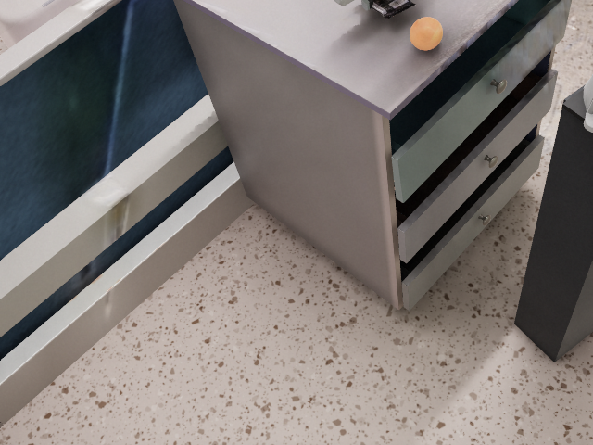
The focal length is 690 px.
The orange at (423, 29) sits 1.20 m from the camera.
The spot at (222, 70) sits 1.58 m from the camera.
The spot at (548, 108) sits 1.75 m from the camera.
